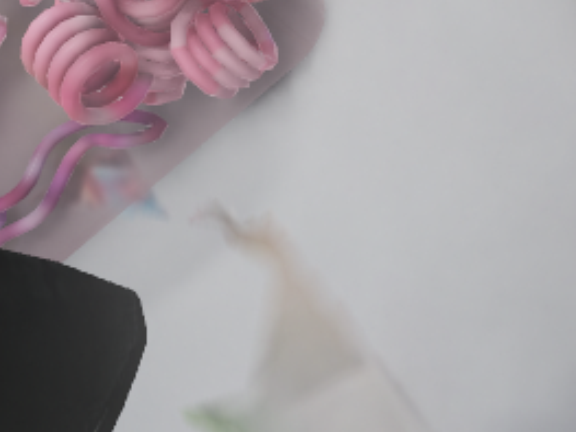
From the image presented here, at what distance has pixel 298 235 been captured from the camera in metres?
0.268

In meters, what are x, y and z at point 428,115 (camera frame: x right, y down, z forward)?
(0.054, -0.038, 0.241)

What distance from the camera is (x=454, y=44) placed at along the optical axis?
237mm

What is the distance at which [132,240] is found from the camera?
1.049ft

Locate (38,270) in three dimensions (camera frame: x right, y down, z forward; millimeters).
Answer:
(-28, 6, 81)

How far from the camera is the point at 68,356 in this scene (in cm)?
9.0

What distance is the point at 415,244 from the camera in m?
0.240

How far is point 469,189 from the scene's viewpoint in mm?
229

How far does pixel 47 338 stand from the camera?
0.275ft

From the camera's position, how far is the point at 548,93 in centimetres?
21.6

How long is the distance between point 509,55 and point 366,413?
14.0cm

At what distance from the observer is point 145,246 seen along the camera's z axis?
315 millimetres

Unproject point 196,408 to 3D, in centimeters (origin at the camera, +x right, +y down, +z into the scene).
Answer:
(-3.6, 8.1, 29.0)
